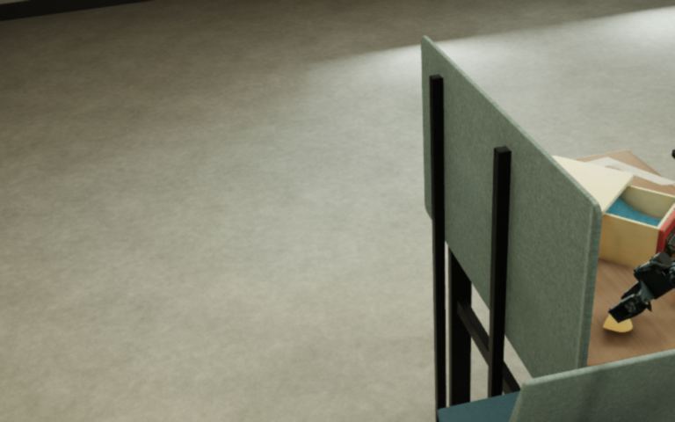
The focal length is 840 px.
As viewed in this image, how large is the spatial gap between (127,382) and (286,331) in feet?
1.469

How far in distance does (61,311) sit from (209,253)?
49.1 centimetres

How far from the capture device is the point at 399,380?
7.017 feet

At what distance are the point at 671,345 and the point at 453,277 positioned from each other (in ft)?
1.980

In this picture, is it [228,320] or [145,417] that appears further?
[228,320]

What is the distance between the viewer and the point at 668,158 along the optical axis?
119.11 inches

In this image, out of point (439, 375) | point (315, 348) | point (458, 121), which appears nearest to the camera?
point (458, 121)

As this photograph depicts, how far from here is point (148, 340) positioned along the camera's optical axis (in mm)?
2351

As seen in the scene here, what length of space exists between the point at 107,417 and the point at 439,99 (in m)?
1.201

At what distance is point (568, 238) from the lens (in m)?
1.100

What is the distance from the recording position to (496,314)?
1392mm

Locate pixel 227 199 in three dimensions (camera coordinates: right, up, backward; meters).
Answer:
(-0.397, 0.043, -3.009)

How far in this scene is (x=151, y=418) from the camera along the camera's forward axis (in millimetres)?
2085

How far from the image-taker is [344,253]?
2.653 m

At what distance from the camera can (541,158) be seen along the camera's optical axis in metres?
1.138

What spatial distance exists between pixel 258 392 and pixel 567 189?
1.271m

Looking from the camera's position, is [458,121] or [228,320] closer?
[458,121]

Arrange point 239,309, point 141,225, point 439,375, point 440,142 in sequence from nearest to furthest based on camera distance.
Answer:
1. point 440,142
2. point 439,375
3. point 239,309
4. point 141,225

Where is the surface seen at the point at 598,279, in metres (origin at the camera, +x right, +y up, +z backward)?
(0.421, -0.110, -1.349)

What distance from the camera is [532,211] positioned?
120.5 centimetres

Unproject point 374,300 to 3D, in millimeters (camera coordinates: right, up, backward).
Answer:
(109, -260, -2434)

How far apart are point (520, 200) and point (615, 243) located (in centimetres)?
23.1

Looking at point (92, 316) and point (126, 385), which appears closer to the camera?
point (126, 385)
